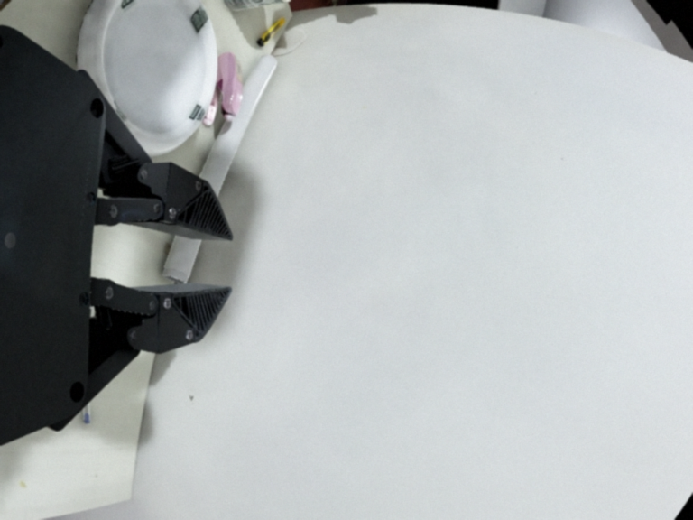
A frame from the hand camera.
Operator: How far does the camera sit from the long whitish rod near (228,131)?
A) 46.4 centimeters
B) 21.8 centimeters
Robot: A) 46.4 centimeters
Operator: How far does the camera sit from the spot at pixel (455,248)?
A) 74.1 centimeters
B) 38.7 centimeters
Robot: B) 38.7 centimeters
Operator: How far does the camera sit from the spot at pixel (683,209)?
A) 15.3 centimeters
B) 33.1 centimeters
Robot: B) 33.1 centimeters
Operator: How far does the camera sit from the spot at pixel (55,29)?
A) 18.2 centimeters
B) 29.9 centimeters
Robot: A) 18.2 centimeters
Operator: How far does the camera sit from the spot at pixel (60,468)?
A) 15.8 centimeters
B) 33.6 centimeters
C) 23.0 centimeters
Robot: C) 23.0 centimeters
